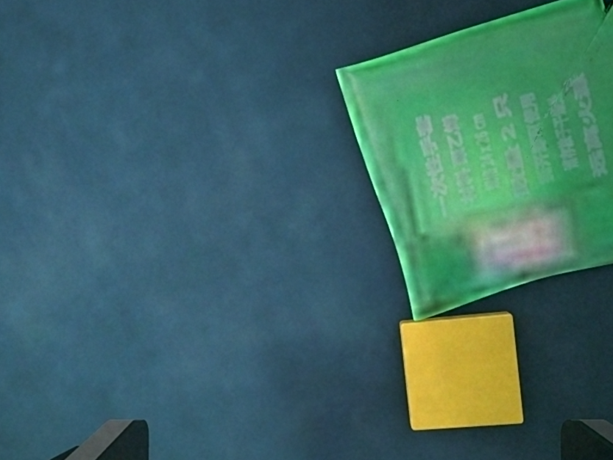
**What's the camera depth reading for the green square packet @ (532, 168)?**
~142 millimeters.

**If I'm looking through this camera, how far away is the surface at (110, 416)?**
~167 millimeters.

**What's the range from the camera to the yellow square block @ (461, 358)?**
~148 millimeters.

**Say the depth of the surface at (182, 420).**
~164 millimeters.

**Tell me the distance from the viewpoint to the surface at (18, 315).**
~170 millimeters.

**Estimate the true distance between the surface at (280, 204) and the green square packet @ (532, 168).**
~82 millimeters.

